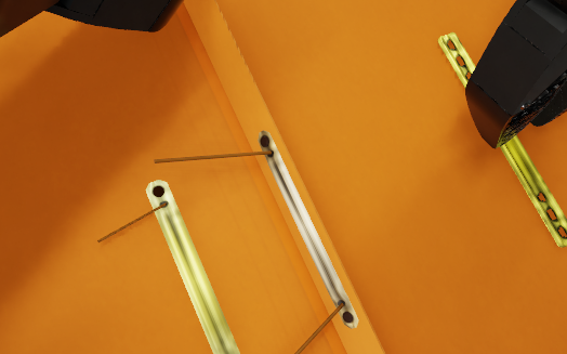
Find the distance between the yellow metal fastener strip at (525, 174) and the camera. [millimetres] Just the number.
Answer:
263
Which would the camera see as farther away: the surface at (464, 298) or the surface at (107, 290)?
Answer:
surface at (464, 298)
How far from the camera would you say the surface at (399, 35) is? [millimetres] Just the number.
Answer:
274
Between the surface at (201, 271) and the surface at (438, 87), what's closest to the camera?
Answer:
surface at (201, 271)
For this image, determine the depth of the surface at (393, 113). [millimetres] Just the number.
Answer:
258
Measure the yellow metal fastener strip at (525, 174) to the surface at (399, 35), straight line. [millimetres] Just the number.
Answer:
106
